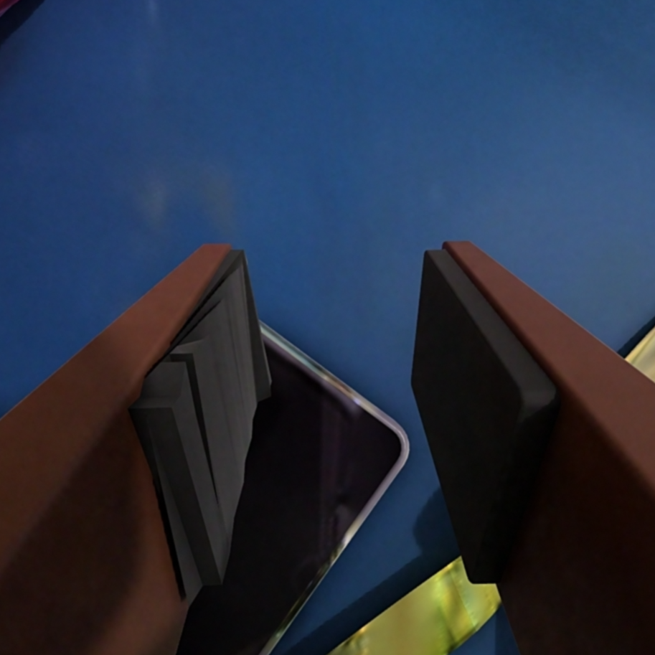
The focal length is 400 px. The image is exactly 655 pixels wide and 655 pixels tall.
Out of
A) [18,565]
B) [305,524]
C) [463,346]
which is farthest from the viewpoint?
[305,524]

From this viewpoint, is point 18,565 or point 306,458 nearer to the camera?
point 18,565

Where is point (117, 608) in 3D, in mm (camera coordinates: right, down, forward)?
(-14, 19, 28)

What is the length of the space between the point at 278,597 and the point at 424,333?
0.10 metres

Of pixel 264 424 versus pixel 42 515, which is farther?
pixel 264 424

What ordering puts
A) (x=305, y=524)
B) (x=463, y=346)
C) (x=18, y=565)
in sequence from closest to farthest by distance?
(x=18, y=565), (x=463, y=346), (x=305, y=524)

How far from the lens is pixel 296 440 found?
0.12 meters

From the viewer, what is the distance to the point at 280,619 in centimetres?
11.8

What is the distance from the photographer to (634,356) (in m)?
0.13

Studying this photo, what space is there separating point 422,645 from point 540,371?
12.1 cm

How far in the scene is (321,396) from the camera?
0.12 metres

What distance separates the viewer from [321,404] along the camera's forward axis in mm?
124

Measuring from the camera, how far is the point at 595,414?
26mm

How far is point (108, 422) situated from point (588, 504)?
1.28 inches

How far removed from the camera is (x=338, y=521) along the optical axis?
120 mm

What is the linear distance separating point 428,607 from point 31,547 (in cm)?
12.8

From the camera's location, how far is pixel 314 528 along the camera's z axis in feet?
0.40

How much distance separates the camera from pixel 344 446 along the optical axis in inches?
4.82

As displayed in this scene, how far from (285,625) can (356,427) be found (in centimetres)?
6.1

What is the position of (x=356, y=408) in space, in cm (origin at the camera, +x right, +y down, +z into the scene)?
(0.9, 2.5, 12.3)

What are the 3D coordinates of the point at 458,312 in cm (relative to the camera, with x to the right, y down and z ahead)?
(1.5, -0.2, 4.4)

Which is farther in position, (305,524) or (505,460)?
(305,524)
